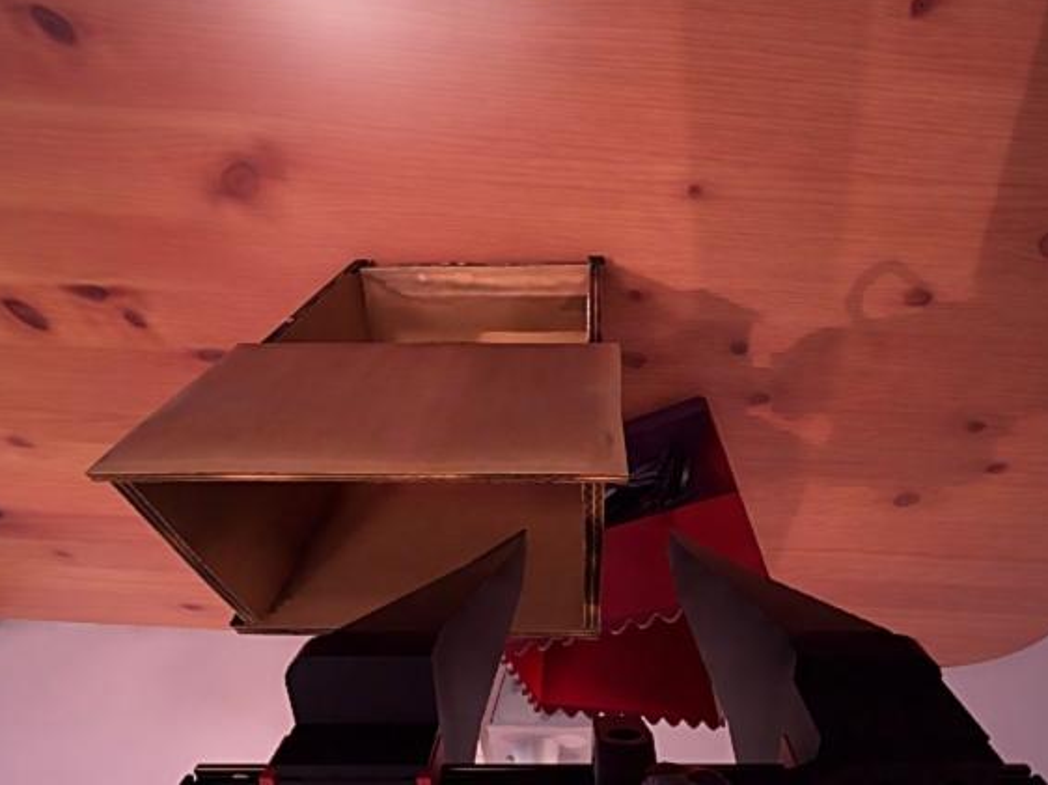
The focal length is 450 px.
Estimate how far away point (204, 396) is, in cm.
16.0
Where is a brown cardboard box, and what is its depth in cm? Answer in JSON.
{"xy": [297, 509], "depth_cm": 21.3}
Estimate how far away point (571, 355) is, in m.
0.178
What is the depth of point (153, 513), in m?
0.145
